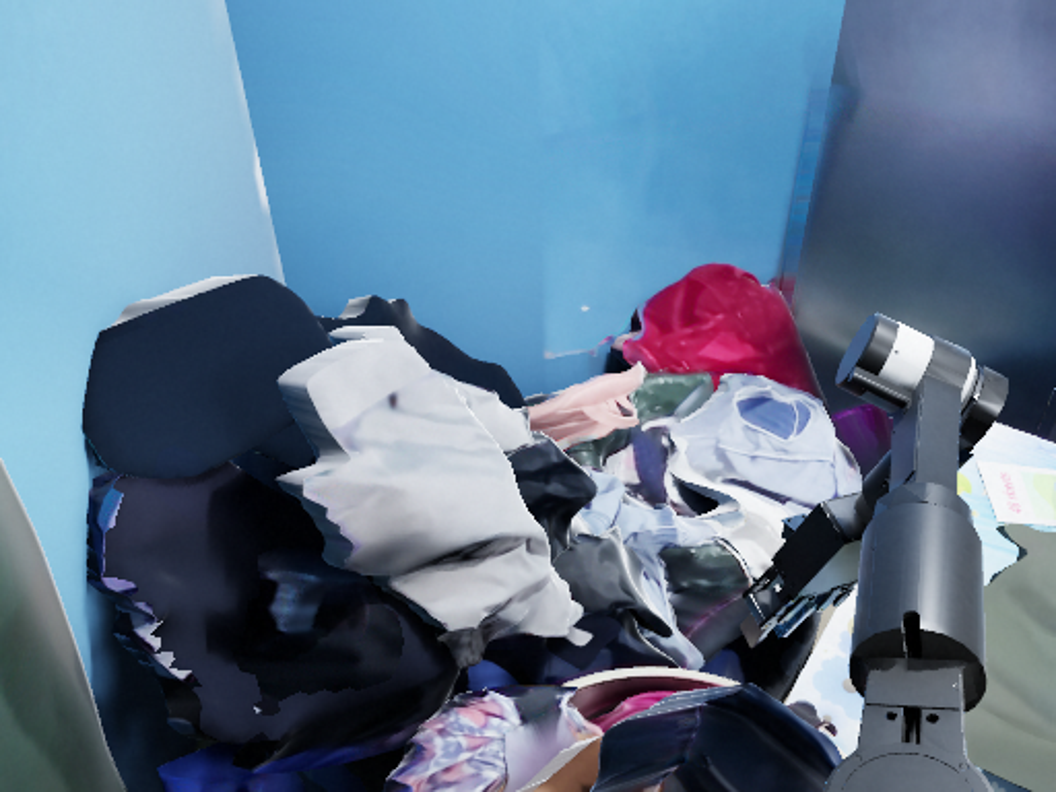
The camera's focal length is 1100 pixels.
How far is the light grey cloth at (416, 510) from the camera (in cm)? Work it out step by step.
Actual size ≈ 32.6 cm
Edge pixels: (319, 352), (495, 639)
Apparent size = sqrt((495 - 319)^2 + (639 - 352)^2) = 337 px
Distance from the camera = focal length * actual size / apparent size = 1100 * 32.6 / 337 = 106.4 cm
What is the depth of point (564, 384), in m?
2.102
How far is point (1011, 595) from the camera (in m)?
1.250
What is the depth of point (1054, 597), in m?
1.200
